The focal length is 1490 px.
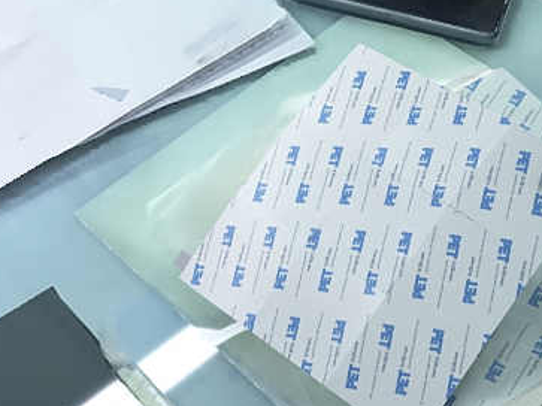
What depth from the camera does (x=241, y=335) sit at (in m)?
0.904

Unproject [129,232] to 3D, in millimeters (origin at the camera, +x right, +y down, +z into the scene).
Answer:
(-90, 19, 949)

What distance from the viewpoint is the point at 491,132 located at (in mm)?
840

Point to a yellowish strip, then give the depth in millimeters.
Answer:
[162, 402], 874 millimeters

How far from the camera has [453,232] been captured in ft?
2.696

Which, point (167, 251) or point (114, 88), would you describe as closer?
point (167, 251)

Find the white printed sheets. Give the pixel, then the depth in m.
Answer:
(324, 173), 0.871 m

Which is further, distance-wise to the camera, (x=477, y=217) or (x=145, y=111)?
(x=145, y=111)

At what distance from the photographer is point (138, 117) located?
1.004 m

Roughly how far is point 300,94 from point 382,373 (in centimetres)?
27.6

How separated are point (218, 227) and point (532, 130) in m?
0.208

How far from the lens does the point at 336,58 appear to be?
1053 mm

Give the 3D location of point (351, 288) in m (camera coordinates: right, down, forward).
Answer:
(0.045, 0.048, 0.834)

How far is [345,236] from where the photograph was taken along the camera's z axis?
2.782 ft

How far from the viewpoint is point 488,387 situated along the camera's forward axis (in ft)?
2.673

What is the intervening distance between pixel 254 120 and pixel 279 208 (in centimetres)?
15.2

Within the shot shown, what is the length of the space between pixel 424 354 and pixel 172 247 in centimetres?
20.5

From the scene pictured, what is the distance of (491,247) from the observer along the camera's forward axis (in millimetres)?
813

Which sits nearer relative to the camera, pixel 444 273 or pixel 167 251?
pixel 444 273
